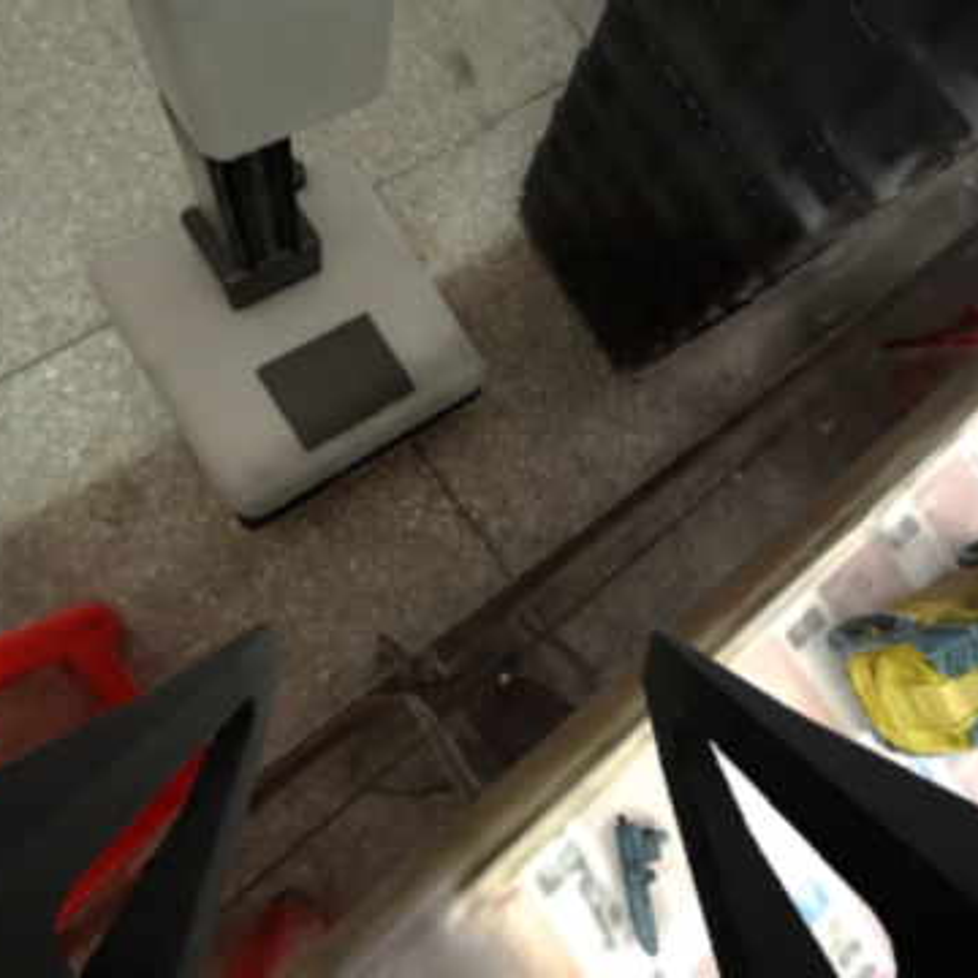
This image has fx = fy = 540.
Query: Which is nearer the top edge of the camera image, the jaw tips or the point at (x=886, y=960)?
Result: the jaw tips
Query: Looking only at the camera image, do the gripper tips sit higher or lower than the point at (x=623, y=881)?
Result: higher
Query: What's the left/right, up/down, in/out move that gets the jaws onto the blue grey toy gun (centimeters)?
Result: right: 9.1 centimeters, then down: 21.7 centimeters, then forward: 6.1 centimeters
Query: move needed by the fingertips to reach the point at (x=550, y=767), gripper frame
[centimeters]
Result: right: 5.9 centimeters, then down: 21.5 centimeters, then forward: 13.3 centimeters
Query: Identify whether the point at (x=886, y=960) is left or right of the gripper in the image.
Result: right
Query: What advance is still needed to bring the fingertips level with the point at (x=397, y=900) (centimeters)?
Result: 8.3 centimeters
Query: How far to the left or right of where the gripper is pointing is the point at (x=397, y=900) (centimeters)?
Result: left: 2.9 centimeters
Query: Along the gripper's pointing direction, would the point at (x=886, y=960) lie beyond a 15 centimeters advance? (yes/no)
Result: no
